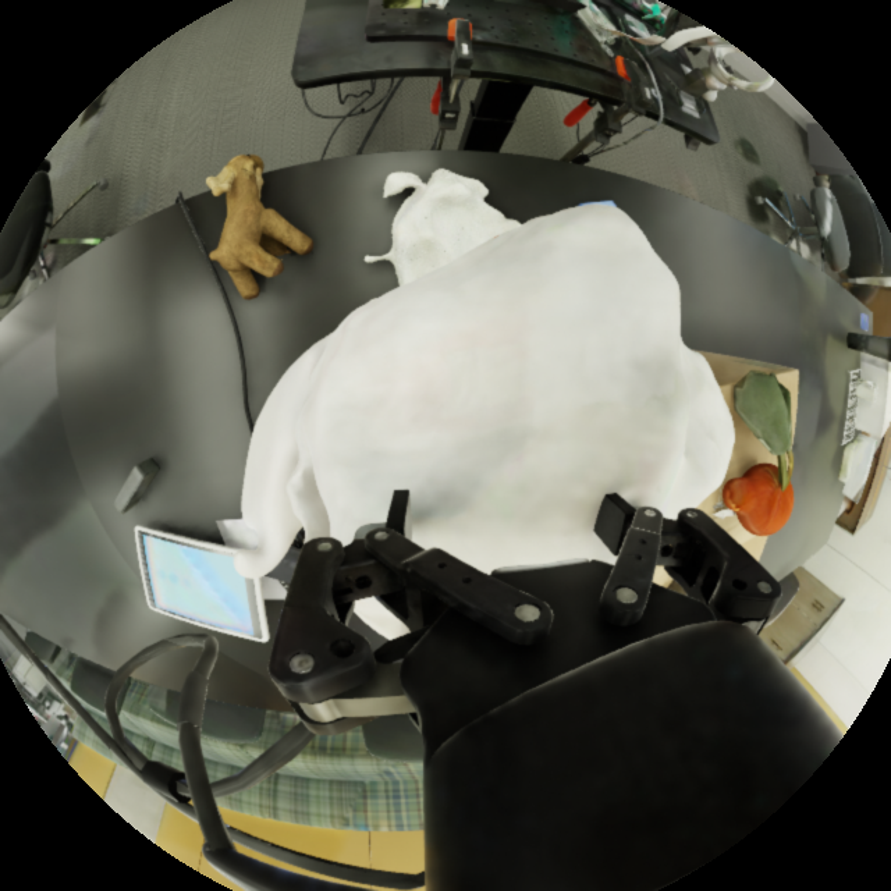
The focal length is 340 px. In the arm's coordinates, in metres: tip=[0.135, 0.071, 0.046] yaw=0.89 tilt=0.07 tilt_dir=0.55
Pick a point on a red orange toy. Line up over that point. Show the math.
Red orange toy: pixel (756, 501)
Spot straight below the gripper: (473, 453)
Offset right in the image ≈ 0.289 m
Offset up in the image ≈ -0.057 m
Image right, in the arm's axes = (cos(yaw), sin(yaw)) = (cos(0.89), sin(0.89)) = (0.629, 0.777)
Image up, in the arm's axes = (-sin(yaw), cos(yaw)) = (-0.777, 0.629)
Move = offset right × image right + offset up × image up = 0.289 × (0.629, 0.777) + (-0.057) × (-0.777, 0.629) = (0.226, 0.189) m
Goal = tip + move = (0.135, 0.071) + (0.226, 0.189) = (0.361, 0.260) m
Distance to move = √(0.226² + 0.189²) = 0.295 m
Lined up before the move (within 0.02 m)? 0.295 ≥ 0.02, so no
